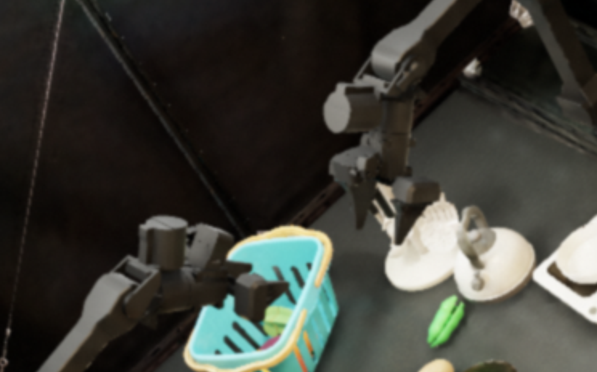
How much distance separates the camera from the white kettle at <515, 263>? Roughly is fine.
4.7 m.

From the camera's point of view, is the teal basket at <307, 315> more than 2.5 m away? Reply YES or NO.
YES.

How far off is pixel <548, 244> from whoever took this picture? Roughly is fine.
4.7 m.

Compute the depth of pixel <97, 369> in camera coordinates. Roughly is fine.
4.9 m.

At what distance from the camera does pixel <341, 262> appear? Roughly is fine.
4.9 m.

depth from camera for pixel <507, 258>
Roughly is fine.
4.7 m.

